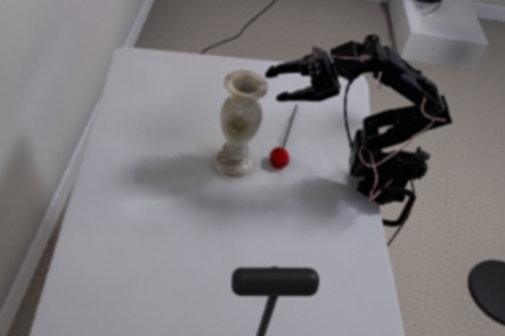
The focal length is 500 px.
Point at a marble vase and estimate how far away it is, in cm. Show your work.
Location: (247, 106)
Opposite edges: (220, 121), (259, 126)
Span in the image = √((259 − 220)² + (126 − 121)²) = 39 px
Physical span ≈ 6.8 cm
Depth = focal length × physical span / span in the image = 500 × 6.8 / 39 = 87.2 cm
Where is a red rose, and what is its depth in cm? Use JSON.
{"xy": [282, 155], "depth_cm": 94.8}
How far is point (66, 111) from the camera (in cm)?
170.0
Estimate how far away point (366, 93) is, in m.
1.161
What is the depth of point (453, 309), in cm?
169.3
